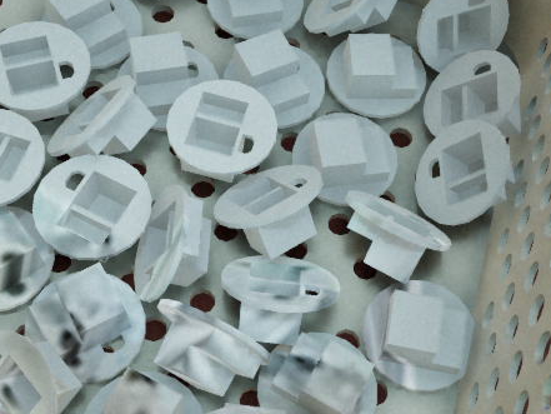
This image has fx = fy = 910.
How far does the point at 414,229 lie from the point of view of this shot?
around 10.7 in

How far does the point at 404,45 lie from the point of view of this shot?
around 12.2 in

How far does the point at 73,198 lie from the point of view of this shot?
around 10.3 in

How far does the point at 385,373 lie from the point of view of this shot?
around 10.1 in

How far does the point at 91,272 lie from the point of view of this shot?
around 9.9 in

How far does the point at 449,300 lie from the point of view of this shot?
around 10.5 in

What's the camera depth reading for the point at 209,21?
around 12.4 in

